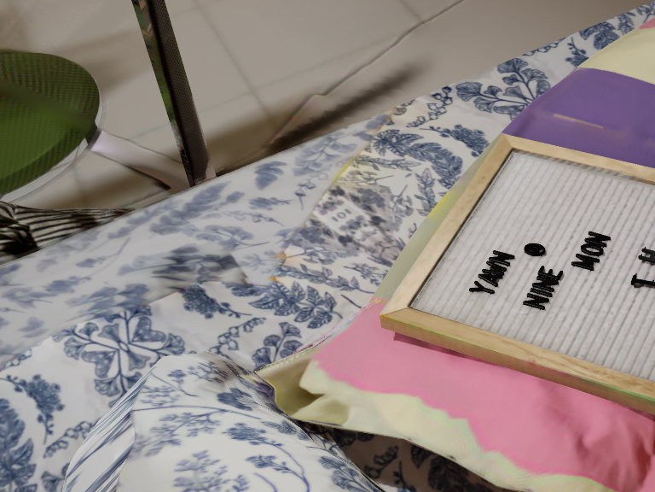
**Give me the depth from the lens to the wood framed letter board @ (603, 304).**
The distance from the camera to the wood framed letter board @ (603, 304) is 91.4 centimetres.

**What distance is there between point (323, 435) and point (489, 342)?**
From point (323, 435) to point (489, 342) it is 15.7 centimetres.

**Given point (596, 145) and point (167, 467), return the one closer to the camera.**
In this photo, of point (596, 145) and point (167, 467), the one closer to the camera is point (167, 467).

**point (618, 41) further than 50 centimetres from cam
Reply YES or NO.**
YES

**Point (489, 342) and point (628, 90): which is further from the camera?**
Of the two, point (489, 342) and point (628, 90), the farther is point (628, 90).

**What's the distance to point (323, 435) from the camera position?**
From where the picture was taken, point (323, 435) is about 96.0 centimetres away.

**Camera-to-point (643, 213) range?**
In this image, the depth of point (643, 213) is roughly 97.6 centimetres.

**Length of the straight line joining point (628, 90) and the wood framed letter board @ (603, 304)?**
Measured in 3D, the distance from point (628, 90) to the wood framed letter board @ (603, 304) is 26.0 centimetres.

